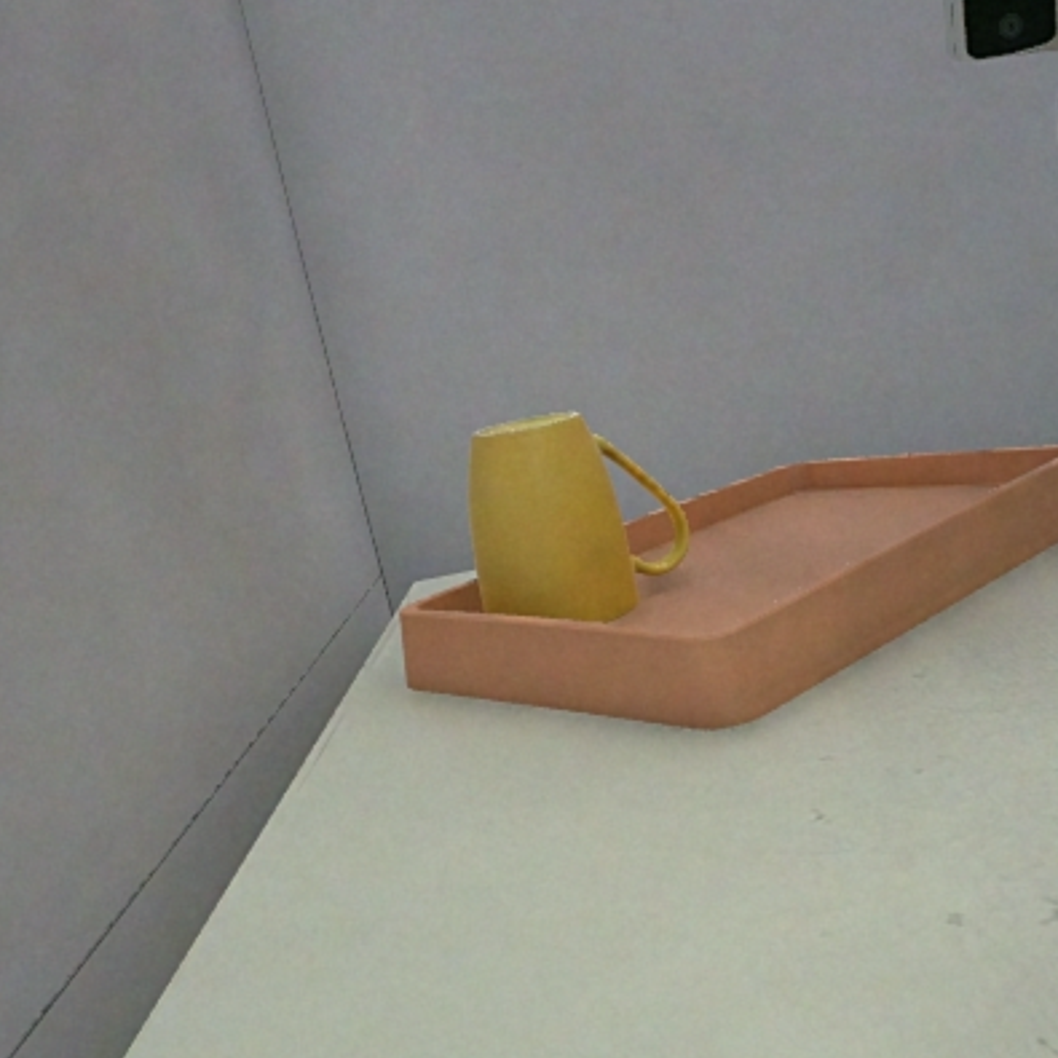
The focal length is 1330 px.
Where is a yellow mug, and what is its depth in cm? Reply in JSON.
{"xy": [526, 520], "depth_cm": 64.7}
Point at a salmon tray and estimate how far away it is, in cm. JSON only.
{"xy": [866, 574], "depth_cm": 60.0}
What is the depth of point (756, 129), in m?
0.993
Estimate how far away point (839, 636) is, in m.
0.582
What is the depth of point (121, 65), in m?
0.668
